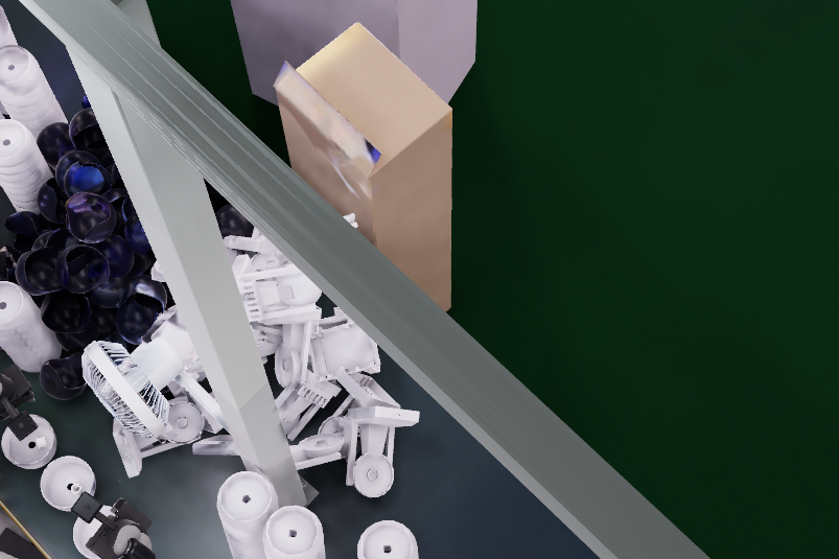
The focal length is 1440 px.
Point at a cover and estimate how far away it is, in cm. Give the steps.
Position in the image: (41, 274)
Endpoints: (31, 250), (43, 294)
Span in pixels = sqrt((43 - 31)^2 + (294 - 250)^2) = 46 px
Physical span ≈ 9.0 cm
Distance = focal length * physical span / span in pixels = 1440 * 9.0 / 46 = 281.7 cm
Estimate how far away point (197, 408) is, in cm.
297.3
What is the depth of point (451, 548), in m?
2.921
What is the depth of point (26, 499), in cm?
299.0
